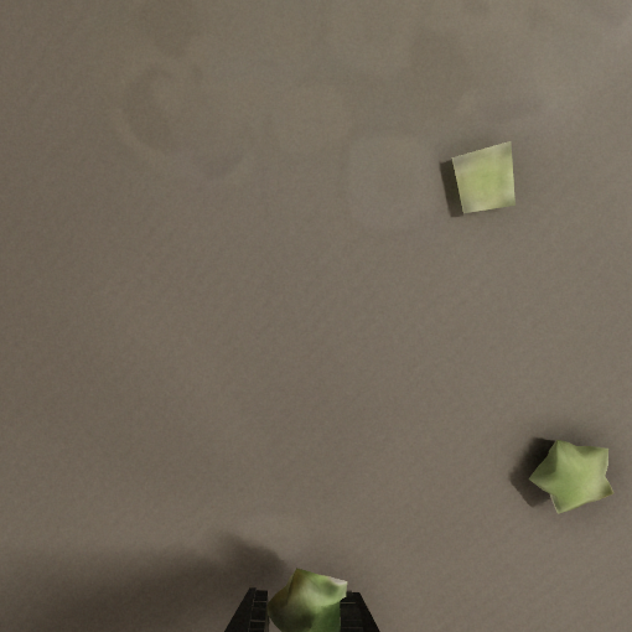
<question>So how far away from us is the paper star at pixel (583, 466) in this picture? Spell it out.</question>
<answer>one hundred six millimetres</answer>
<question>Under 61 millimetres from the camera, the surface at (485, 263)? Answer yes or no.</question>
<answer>no</answer>
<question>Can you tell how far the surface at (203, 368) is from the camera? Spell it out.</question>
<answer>one hundred eight millimetres</answer>
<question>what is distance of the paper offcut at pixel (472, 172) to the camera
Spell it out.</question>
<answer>ninety-five millimetres</answer>
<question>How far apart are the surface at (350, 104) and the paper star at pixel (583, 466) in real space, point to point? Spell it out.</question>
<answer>eighty millimetres</answer>
